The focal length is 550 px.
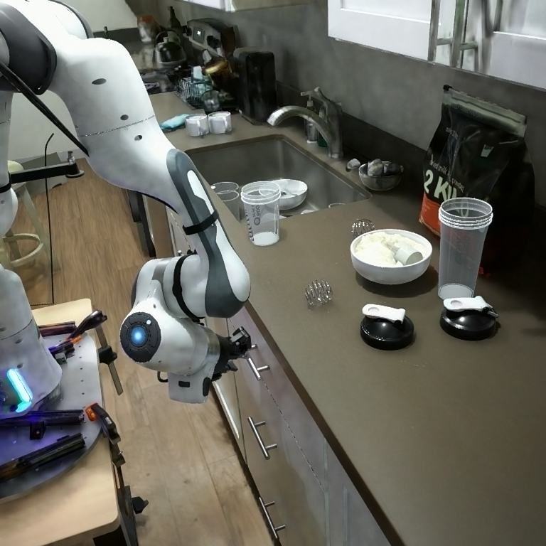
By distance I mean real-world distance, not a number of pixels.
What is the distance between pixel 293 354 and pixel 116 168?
0.437 metres

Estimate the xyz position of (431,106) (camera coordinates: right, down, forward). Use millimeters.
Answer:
(419, -440, 1445)

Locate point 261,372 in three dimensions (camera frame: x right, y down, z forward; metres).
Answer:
(-0.024, 0.220, 1.201)

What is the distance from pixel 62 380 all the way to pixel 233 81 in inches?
63.90

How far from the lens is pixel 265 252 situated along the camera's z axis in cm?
128.8

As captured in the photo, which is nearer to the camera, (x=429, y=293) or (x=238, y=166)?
(x=429, y=293)

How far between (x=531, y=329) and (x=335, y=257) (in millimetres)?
439

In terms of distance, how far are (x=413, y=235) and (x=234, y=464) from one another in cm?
114.8

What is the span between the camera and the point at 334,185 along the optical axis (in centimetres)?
174.9

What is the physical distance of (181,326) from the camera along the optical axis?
814 millimetres

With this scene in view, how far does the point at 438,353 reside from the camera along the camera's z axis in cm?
93.4

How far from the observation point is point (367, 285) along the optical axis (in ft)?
3.717

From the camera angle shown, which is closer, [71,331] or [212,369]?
[212,369]

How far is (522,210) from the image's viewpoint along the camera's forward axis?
108.7 centimetres

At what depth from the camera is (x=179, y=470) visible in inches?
75.25

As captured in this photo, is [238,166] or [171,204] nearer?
[171,204]

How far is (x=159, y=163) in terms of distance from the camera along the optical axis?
73.7 centimetres
